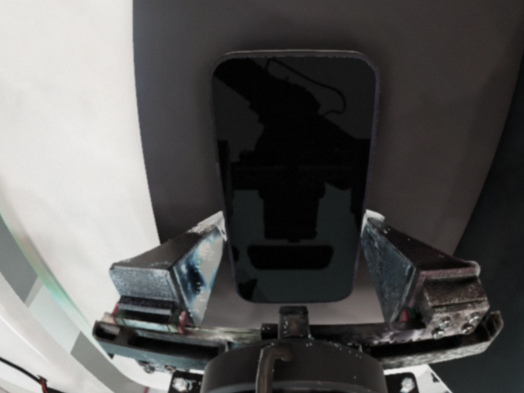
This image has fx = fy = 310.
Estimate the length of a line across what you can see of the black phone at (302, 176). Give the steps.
Real size ≈ 8.0 cm
Endpoints: (217, 176), (370, 176)
Apparent size = 370 − 217 = 153 px
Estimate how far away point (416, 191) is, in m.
0.187
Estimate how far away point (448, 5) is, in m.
0.133
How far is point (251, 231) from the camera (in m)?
0.176
